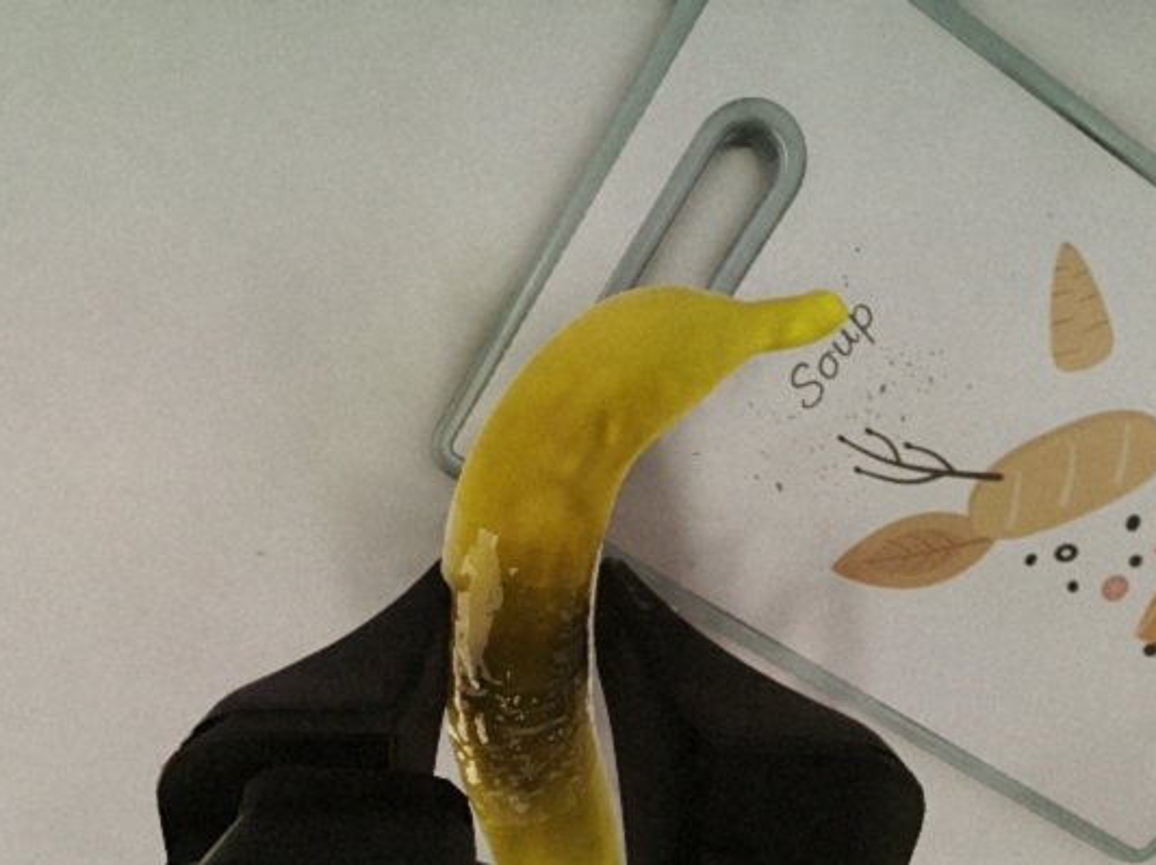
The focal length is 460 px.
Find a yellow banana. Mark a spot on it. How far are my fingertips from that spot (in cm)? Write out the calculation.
Where the fingertips would meet: at (517, 582), depth: about 12.4 cm
Yellow banana: at (515, 729), depth: about 9.4 cm
Ahead = object depth - fingertip depth = 9.4 - 12.4 = -3.0 cm
Right of the fingertips: about 0.1 cm
Down from the fingertips: about 2.1 cm
Total distance = sqrt(ahead^2 + right^2 + down^2) = sqrt((-3.0)^2 + 0.1^2 + 2.1^2) = 3.7 cm
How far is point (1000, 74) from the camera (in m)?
0.152
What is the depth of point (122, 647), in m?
0.193
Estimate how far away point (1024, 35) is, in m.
0.161
